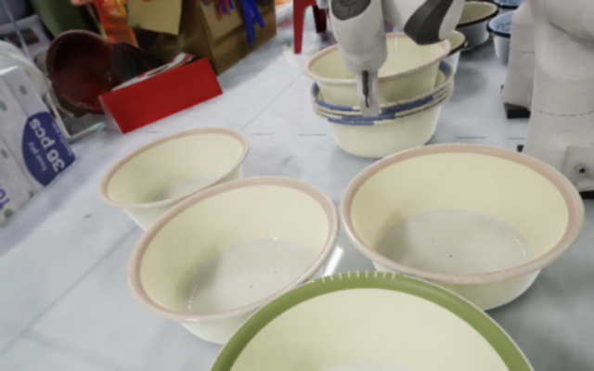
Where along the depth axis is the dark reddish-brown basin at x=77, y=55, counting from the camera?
Approximately 1.86 metres.
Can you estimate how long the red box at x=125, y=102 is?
It comes to about 0.45 metres.
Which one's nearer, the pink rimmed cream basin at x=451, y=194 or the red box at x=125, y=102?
The nearer one is the pink rimmed cream basin.
